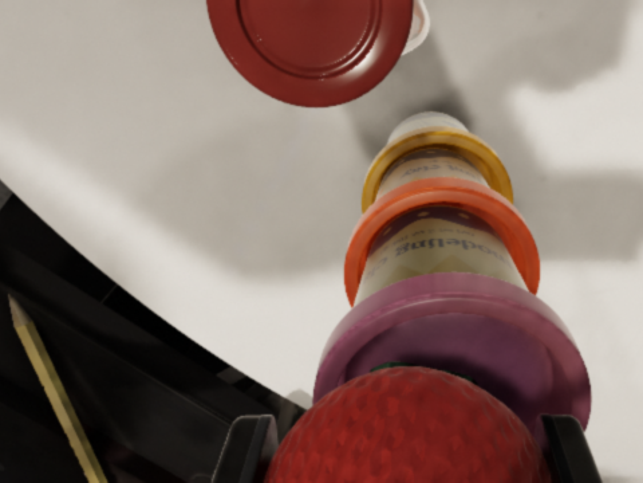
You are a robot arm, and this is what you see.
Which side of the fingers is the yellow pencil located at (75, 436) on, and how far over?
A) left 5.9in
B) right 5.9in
A
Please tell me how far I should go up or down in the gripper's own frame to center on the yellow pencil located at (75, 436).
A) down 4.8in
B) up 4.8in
A
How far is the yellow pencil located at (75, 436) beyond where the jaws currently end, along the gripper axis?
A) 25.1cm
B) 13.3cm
B
